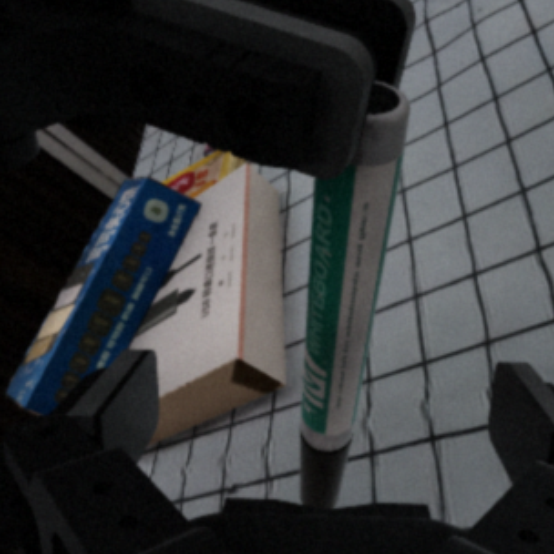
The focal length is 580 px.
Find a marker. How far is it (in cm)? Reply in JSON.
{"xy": [339, 221], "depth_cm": 10.8}
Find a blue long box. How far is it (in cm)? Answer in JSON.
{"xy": [137, 256], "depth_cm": 47.0}
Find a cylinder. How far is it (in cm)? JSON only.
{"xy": [323, 485], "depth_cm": 18.4}
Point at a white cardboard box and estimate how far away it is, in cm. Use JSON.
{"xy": [215, 338], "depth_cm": 39.4}
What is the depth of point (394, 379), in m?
0.34
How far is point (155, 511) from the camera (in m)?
0.07
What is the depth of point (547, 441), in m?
0.11
